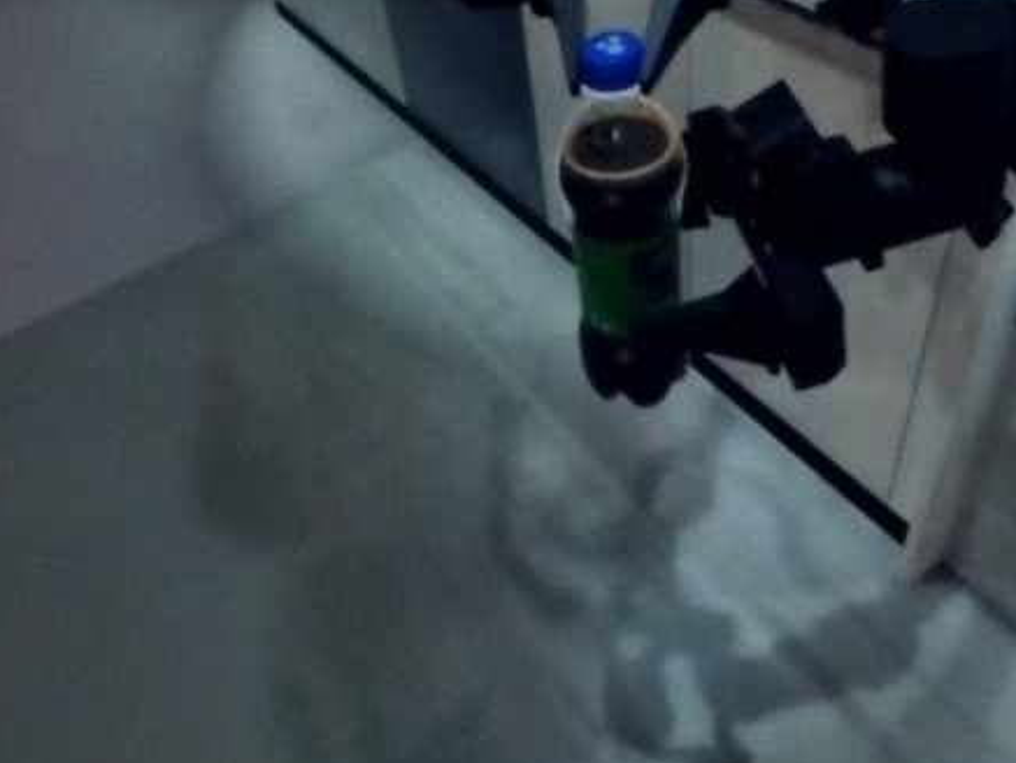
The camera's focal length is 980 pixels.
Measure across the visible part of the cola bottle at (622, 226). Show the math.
True size ≈ 18.1 cm
Edges: (619, 91), (626, 397)
Size in the image = √((626 − 619)² + (397 − 91)²) = 306 px
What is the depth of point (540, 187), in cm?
191.4
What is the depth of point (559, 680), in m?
1.384
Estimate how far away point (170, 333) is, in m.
2.060
